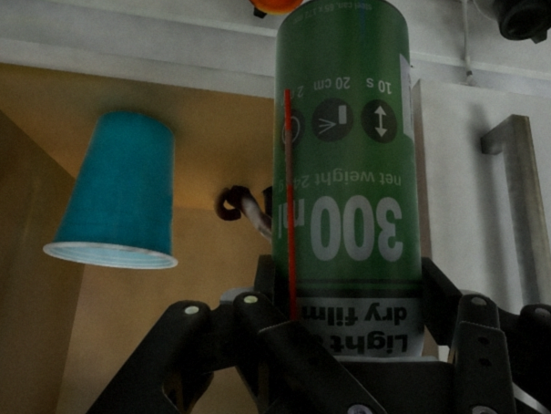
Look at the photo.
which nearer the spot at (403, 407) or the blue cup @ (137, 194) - the spot at (403, 407)
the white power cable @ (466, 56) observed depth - 673 millimetres
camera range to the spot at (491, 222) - 238 millimetres
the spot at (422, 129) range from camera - 256 millimetres
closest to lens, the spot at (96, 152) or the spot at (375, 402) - the spot at (375, 402)
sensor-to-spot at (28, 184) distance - 358 millimetres
